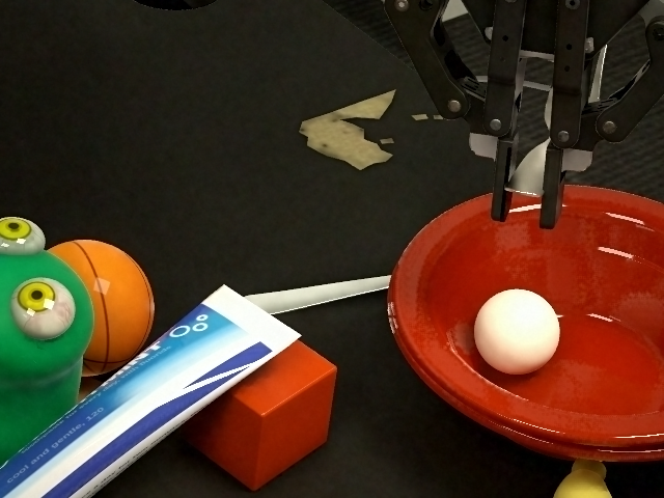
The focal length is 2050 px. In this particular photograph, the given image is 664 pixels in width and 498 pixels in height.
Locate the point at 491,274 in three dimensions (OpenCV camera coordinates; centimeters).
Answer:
(7.6, 1.2, 97.5)

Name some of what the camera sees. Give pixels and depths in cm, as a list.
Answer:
- utensil (304, 295): 99.2 cm
- white ball (521, 341): 93.1 cm

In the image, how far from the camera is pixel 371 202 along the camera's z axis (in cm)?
106.3

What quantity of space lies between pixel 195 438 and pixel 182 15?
35.2 centimetres

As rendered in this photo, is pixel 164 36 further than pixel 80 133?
Yes

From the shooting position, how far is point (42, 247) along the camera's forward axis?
0.844 metres

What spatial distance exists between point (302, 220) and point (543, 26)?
250mm

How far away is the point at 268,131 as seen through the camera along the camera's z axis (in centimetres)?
110.2

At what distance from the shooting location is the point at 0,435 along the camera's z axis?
2.797 ft

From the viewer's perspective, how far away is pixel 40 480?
82.5 centimetres

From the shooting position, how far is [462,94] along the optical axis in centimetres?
84.7

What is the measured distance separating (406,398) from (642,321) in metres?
0.124

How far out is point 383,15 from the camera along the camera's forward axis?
2548 mm

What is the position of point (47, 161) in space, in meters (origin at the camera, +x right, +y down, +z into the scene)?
(-0.148, -0.045, 1.061)

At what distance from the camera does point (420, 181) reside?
3.548 feet

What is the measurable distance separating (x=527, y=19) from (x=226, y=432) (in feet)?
0.724

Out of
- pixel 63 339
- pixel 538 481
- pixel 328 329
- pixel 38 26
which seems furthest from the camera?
pixel 38 26
